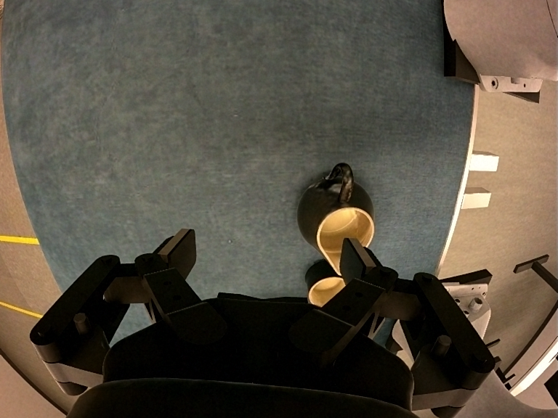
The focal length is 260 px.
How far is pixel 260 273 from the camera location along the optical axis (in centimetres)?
35.7

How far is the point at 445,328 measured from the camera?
0.065 metres

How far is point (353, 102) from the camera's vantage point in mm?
267

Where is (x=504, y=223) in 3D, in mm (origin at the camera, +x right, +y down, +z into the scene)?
(1505, 99, 1276)

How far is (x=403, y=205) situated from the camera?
32.5 cm

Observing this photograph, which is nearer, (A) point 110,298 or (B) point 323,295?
(A) point 110,298

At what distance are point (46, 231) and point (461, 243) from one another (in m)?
1.804

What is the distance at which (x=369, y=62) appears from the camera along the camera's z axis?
24.7 centimetres

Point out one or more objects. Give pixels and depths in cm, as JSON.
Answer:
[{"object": "black pitcher", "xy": [346, 214], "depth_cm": 32.1}]

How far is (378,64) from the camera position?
9.77 inches

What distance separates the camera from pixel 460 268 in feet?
4.569

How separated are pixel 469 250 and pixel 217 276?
1638 millimetres

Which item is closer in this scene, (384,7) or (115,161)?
(384,7)

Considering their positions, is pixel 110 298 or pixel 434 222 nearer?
pixel 110 298

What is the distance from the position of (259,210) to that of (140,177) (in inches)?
6.07

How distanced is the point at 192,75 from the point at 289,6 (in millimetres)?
128

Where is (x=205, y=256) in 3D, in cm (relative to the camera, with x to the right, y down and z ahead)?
(-10.0, 6.5, 34.0)

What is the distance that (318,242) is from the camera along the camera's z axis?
0.842 feet
